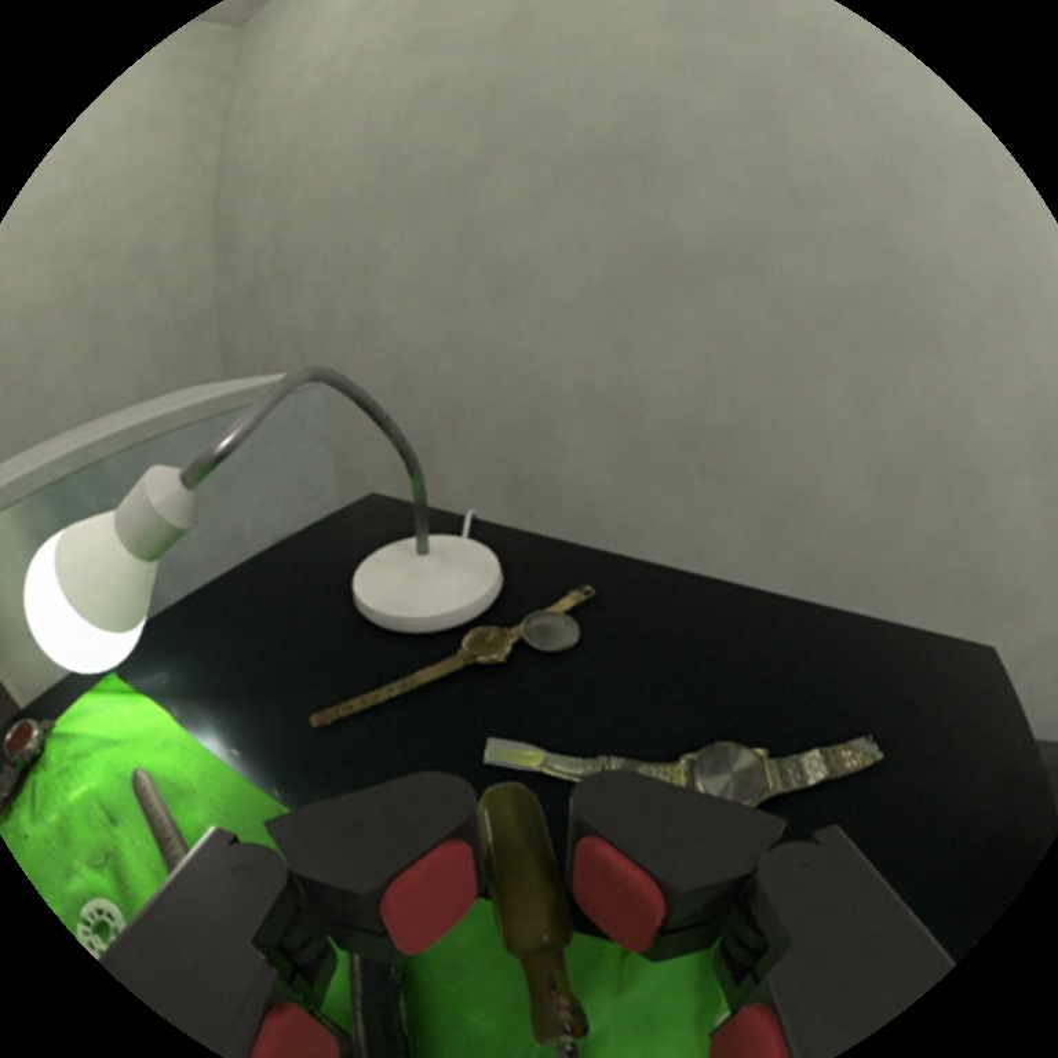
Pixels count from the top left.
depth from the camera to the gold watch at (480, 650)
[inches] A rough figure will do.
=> 10 in
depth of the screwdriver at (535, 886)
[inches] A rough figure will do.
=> 4 in
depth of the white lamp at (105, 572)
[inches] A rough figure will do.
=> 5 in
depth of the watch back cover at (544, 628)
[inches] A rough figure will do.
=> 11 in
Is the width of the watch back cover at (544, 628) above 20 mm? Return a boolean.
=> true
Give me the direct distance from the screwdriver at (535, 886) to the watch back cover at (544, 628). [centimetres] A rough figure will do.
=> 19 cm
